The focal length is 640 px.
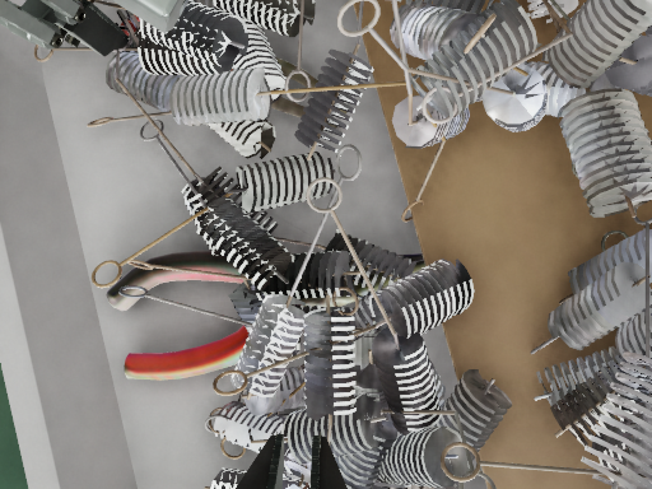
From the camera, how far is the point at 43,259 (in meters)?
0.30

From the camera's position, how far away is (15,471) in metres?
0.96

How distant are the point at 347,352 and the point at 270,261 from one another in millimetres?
46

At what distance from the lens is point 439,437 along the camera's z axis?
235 millimetres

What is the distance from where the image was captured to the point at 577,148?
0.23 m

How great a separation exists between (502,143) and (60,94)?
0.21 m

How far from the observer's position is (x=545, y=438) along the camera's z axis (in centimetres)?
27.4

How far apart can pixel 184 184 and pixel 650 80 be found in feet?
0.69

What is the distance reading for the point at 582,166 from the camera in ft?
0.74

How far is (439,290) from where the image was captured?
25.0 cm

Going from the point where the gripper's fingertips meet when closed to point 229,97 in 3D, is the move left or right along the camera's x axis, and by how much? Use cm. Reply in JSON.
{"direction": "left", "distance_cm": 3.0}

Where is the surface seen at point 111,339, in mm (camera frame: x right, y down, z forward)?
(-107, 47, 319)

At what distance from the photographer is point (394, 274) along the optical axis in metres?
0.27

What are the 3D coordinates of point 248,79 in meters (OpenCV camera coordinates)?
(-0.030, -0.064, 0.246)

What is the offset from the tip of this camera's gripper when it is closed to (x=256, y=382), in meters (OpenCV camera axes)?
(-0.020, 0.006, 0.091)

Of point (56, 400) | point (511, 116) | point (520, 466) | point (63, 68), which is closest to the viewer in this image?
point (520, 466)

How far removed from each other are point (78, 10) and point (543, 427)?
25.0cm

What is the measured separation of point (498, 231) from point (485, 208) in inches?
0.44

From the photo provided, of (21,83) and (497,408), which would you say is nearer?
(497,408)

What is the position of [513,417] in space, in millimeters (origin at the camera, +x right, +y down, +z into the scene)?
(81, 74, 274)

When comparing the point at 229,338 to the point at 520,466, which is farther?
the point at 229,338

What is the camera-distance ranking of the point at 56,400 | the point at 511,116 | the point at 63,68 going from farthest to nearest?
the point at 63,68, the point at 56,400, the point at 511,116

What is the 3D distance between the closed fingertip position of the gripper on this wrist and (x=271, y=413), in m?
0.14

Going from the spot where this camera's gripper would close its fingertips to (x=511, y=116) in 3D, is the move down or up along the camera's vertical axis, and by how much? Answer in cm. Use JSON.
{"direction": "up", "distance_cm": 9.4}

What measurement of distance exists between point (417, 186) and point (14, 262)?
0.18m

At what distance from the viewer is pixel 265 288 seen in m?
0.26
